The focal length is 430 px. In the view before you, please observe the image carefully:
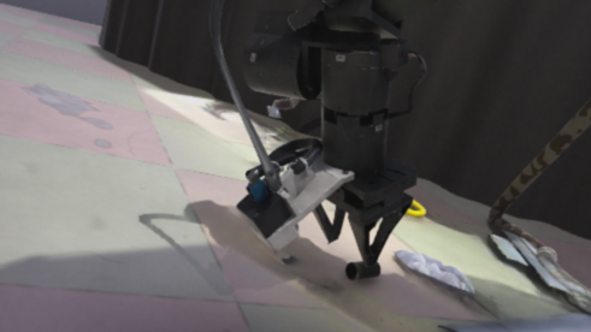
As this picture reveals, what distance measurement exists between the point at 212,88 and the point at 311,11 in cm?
104.1

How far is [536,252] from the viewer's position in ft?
2.228

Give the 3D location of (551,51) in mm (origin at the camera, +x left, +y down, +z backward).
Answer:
(-554, -248, -923)

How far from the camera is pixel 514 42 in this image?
932 mm

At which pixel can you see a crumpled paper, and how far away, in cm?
[420, 261], 50.2 cm

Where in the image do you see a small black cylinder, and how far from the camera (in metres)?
(353, 273), 0.445 metres

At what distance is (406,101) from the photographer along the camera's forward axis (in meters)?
1.064

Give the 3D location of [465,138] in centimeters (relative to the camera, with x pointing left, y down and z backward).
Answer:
(-40.1, -6.4, -101.0)

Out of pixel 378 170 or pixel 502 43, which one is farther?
pixel 502 43

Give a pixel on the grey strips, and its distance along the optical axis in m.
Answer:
(526,249), 0.675 m

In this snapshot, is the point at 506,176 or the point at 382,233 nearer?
the point at 382,233

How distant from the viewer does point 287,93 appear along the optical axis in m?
0.372

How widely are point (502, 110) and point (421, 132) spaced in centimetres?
18.2

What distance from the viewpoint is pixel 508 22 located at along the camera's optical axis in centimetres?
95.1

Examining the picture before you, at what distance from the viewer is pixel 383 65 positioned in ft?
1.062

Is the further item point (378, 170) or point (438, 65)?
point (438, 65)

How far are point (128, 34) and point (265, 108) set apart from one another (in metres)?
0.589

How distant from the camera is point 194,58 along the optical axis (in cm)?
132.1

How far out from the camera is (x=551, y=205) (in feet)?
3.343

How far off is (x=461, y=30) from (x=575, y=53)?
23.9 centimetres
